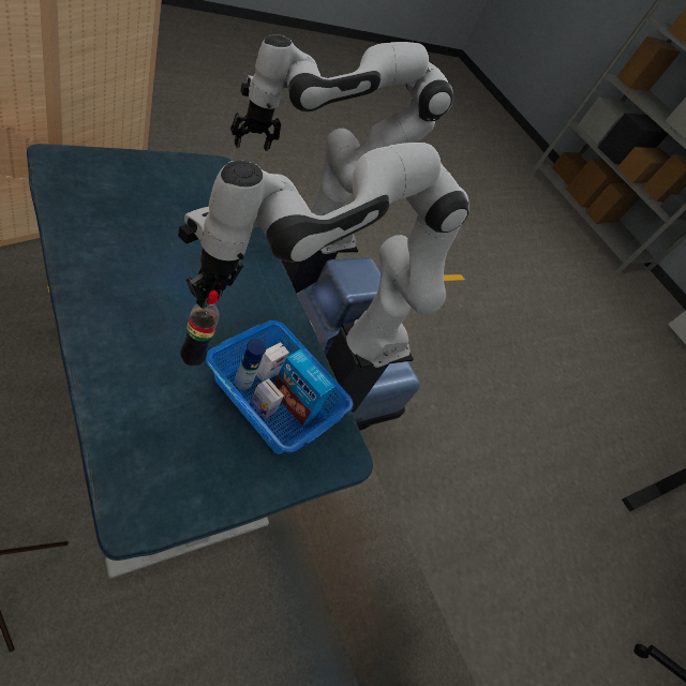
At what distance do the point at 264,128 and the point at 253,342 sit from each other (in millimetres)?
683

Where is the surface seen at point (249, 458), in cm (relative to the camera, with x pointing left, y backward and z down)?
(24.0, -138.2, 29.4)

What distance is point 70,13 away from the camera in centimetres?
190.5

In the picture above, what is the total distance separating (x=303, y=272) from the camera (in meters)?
2.047

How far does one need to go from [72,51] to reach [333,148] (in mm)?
1110

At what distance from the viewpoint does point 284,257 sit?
98.8 centimetres

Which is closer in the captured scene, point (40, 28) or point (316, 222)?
point (316, 222)

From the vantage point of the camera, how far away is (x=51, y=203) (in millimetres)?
1658

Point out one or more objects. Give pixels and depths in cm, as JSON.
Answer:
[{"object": "blue basket", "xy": [229, 370], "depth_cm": 151.0}, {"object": "soda bottle", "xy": [193, 346], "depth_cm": 126.0}, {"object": "blue snack box", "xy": [299, 374], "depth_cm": 139.4}]

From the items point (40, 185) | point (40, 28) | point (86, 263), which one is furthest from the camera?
point (40, 28)

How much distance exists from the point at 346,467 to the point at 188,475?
1.367 ft

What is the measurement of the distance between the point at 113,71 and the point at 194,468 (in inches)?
70.90

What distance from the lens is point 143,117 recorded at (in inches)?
101.30

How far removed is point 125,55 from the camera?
2244 millimetres

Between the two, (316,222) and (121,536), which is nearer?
(316,222)

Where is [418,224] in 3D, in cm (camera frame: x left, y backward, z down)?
(-18.9, -135.4, -29.6)

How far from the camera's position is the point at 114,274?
1578mm

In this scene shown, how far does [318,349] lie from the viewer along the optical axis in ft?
5.512
